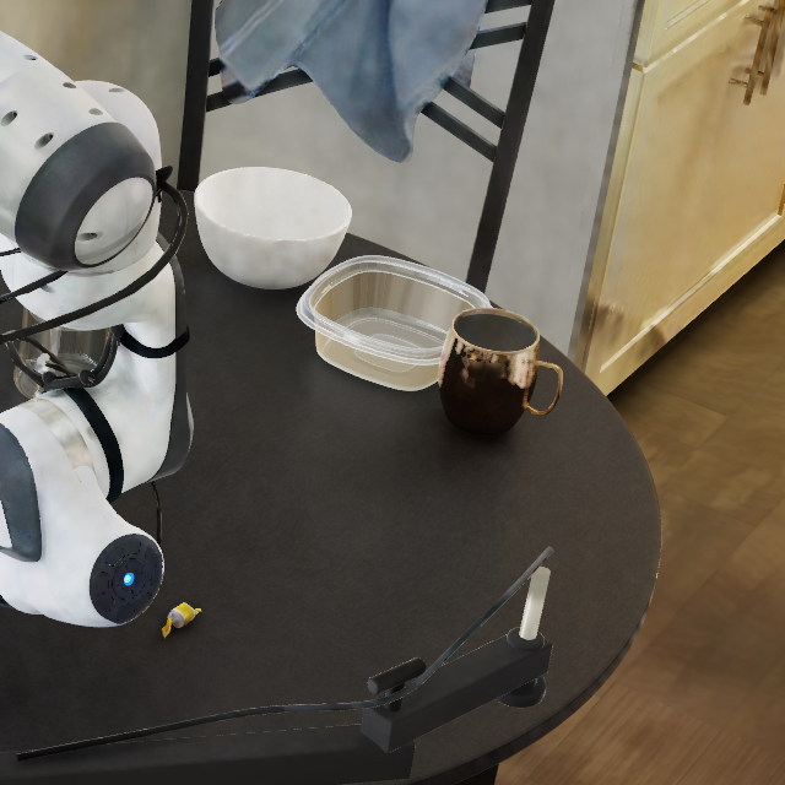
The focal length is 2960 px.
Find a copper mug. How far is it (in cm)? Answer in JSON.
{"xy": [482, 356], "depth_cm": 278.7}
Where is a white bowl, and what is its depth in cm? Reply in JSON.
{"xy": [268, 233], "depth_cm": 310.6}
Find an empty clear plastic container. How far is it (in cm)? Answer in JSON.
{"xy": [336, 303], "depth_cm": 297.3}
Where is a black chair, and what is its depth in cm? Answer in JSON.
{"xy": [536, 19], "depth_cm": 362.2}
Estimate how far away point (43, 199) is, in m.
1.881
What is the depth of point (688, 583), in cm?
401.7
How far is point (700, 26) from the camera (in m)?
3.925
